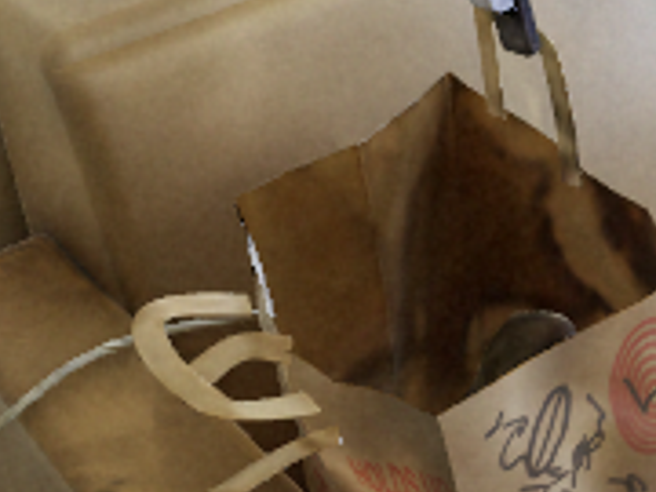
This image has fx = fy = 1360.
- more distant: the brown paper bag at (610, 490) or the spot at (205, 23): The spot at (205, 23).
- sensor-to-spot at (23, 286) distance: 37.3 inches.
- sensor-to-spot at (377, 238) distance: 33.8 inches.
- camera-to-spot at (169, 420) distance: 32.9 inches.
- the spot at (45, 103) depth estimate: 35.1 inches.
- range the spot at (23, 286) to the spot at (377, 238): 10.1 inches.
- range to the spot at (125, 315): 36.2 inches.
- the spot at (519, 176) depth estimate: 34.7 inches.
